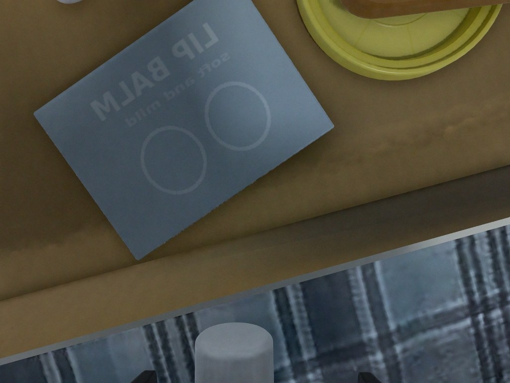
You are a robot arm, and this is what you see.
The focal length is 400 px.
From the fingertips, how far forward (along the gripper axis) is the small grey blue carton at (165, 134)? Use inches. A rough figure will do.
The small grey blue carton: 1 inch.
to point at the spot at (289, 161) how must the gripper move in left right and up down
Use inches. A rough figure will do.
Adjust 0 inches to the right and 2 inches up.
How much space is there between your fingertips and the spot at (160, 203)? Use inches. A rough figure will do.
2 inches away.
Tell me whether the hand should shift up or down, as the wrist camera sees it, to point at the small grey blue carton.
Nudge it up.
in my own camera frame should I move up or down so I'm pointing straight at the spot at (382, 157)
Camera frame says up.
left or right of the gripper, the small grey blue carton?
It's left for the small grey blue carton.
